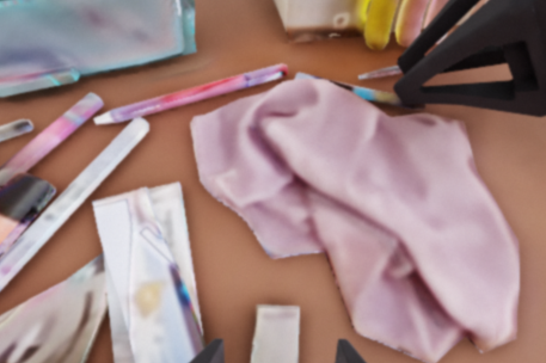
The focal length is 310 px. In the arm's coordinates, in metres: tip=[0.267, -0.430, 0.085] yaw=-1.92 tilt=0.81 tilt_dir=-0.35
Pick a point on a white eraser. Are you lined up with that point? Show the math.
White eraser: at (280, 320)
Spot straight below the gripper: (281, 353)
Gap right in the image: about -0.001 m
Gap up in the image: about 0.015 m
Image right, in the arm's axes = (cos(yaw), sin(yaw)) = (cos(-1.92), sin(-1.92)) = (-0.342, -0.940)
Image up, in the arm's axes = (-sin(yaw), cos(yaw)) = (0.940, -0.342)
Move = gap right * image right + gap up * image up = -0.001 * (-0.342, -0.940) + 0.015 * (0.940, -0.342) = (0.014, -0.004) m
Goal = tip + move = (0.267, -0.430) + (0.014, -0.004) = (0.281, -0.434) m
Length of the move = sqrt(0.014^2 + (-0.004)^2) = 0.015 m
Lined up (within 0.02 m)? 0.015 < 0.02, so yes
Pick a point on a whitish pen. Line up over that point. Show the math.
Whitish pen: at (102, 164)
Spot straight below the gripper: (281, 353)
Gap right in the image: about -0.114 m
Gap up in the image: about 0.098 m
Image right, in the arm's axes = (cos(yaw), sin(yaw)) = (cos(-1.92), sin(-1.92)) = (-0.342, -0.940)
Image up, in the arm's axes = (-sin(yaw), cos(yaw)) = (0.940, -0.342)
Move = gap right * image right + gap up * image up = -0.114 * (-0.342, -0.940) + 0.098 * (0.940, -0.342) = (0.131, 0.074) m
Goal = tip + move = (0.267, -0.430) + (0.131, 0.074) = (0.398, -0.356) m
Length of the move = sqrt(0.131^2 + 0.074^2) = 0.150 m
Lined up already (within 0.02 m)? 0.150 >= 0.02, so no
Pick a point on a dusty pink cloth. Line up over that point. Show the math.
Dusty pink cloth: at (292, 155)
Spot straight below the gripper: (281, 353)
Gap right in the image: about 0.000 m
Gap up in the image: about 0.106 m
Image right, in the arm's axes = (cos(yaw), sin(yaw)) = (cos(-1.92), sin(-1.92)) = (-0.342, -0.940)
Image up, in the arm's axes = (-sin(yaw), cos(yaw)) = (0.940, -0.342)
Move = gap right * image right + gap up * image up = 0.000 * (-0.342, -0.940) + 0.106 * (0.940, -0.342) = (0.100, -0.036) m
Goal = tip + move = (0.267, -0.430) + (0.100, -0.036) = (0.367, -0.466) m
Length of the move = sqrt(0.100^2 + (-0.036)^2) = 0.106 m
Lined up already (within 0.02 m)? 0.106 >= 0.02, so no
